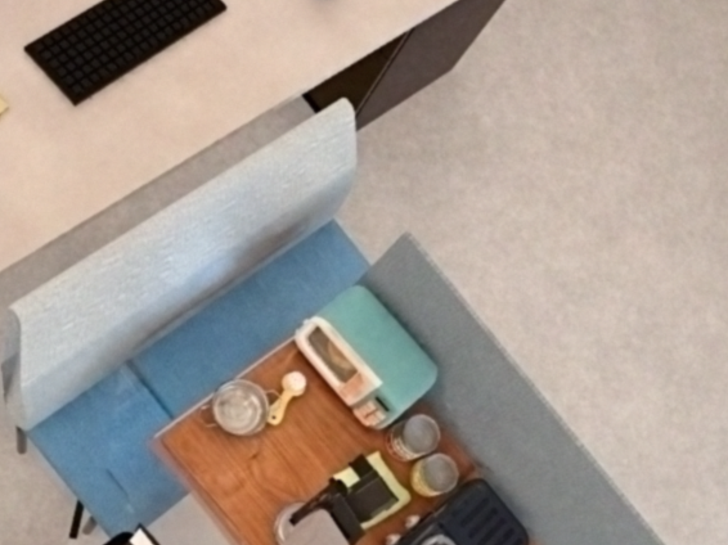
The estimated width of the teal toy microwave at [387, 366] is 0.21 metres.
To fit around the silver pot at [243, 417], the fingers should spread 0.10 metres.
The distance from the camera to the yellow pineapple can at [431, 474] is 1.64 metres.
Relative to the camera, the tomato sauce can at [413, 433] sits at a depth of 1.62 metres.
